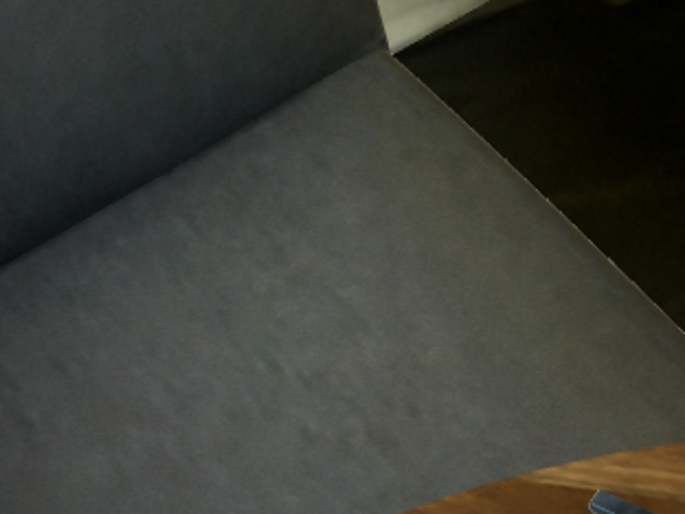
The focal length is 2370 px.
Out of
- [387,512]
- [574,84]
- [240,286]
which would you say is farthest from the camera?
[574,84]

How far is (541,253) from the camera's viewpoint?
5.903 feet

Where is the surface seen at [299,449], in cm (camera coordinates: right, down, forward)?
(-3.1, 13.8, 169.9)

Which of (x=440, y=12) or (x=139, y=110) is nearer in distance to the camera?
(x=139, y=110)

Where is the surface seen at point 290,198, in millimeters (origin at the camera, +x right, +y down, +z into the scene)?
(-40, -46, 1856)

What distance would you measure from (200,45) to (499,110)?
0.605m

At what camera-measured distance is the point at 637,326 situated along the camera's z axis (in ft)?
5.732

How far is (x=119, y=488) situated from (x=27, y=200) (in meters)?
0.262

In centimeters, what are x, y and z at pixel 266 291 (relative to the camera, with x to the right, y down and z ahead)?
(-5.7, 2.6, 179.8)

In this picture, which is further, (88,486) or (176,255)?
(176,255)

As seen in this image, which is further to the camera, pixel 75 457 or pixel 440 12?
pixel 440 12

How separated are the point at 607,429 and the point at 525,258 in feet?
0.568

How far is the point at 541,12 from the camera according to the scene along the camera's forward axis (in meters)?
2.476

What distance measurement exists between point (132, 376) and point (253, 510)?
0.519ft

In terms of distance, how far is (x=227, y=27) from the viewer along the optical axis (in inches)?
73.15

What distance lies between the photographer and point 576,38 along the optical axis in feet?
8.018

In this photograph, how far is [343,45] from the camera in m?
1.936

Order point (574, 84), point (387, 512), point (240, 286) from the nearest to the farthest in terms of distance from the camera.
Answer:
point (387, 512) → point (240, 286) → point (574, 84)

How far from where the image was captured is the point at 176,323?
1.788 meters

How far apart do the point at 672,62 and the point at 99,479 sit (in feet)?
3.076

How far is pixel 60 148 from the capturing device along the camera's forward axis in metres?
1.823

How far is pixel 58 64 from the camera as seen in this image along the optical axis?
5.860 ft

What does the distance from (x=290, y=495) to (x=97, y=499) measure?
0.457 feet
